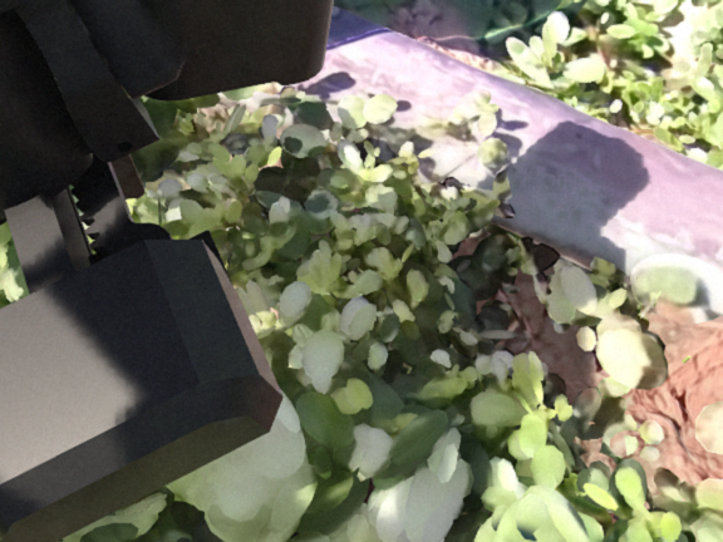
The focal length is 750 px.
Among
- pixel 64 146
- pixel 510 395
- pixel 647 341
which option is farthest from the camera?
pixel 647 341

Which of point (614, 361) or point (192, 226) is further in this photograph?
point (614, 361)

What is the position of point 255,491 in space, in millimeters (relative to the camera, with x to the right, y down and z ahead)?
(-30, 62, 215)

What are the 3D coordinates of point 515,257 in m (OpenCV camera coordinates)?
(0.077, -0.007, 0.374)

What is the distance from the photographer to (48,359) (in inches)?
5.73

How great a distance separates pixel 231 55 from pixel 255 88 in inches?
8.75

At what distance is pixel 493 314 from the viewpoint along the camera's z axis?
1.189 ft

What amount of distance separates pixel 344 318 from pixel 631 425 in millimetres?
164

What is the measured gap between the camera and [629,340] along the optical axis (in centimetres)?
33.0

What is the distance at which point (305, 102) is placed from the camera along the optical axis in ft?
1.192

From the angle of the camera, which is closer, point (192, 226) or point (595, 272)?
point (192, 226)

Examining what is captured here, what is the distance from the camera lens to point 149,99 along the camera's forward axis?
31.0cm

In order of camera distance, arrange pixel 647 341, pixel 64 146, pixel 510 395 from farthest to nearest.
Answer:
pixel 647 341
pixel 510 395
pixel 64 146

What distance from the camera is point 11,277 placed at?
26.3 cm

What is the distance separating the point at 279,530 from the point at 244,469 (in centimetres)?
1.9

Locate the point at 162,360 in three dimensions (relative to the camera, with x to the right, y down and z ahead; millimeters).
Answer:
(-37, 17, 142)

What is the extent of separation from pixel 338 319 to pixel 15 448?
142 mm

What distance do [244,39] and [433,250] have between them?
20.0 centimetres

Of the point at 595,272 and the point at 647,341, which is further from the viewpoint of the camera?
the point at 595,272

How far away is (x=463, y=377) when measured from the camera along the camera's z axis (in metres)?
0.279

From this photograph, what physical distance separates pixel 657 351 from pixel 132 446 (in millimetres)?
250

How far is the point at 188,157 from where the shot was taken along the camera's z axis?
31.1 cm

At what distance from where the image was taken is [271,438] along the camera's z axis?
202 mm
